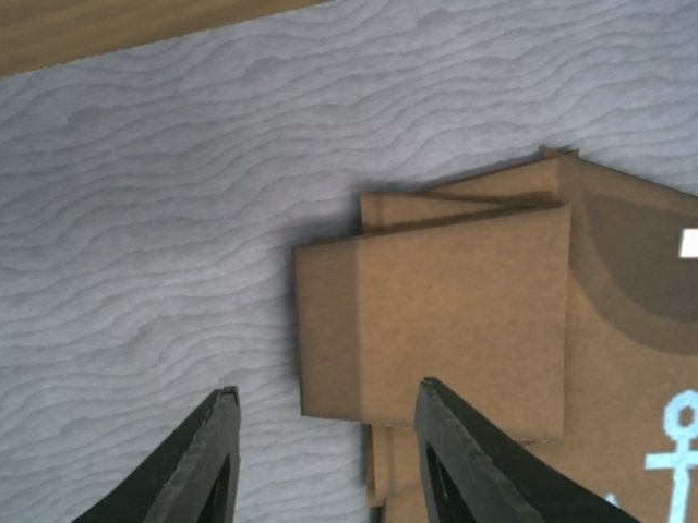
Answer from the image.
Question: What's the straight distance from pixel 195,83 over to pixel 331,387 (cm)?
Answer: 11.9 centimetres

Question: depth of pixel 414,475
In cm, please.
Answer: 15.5 centimetres

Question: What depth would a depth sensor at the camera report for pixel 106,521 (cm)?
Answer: 4.8 centimetres

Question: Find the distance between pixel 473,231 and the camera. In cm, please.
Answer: 14.1 centimetres

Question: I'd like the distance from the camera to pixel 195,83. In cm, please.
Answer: 13.5 centimetres

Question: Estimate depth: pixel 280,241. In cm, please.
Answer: 14.7 centimetres

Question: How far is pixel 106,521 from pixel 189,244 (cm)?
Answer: 10.7 centimetres

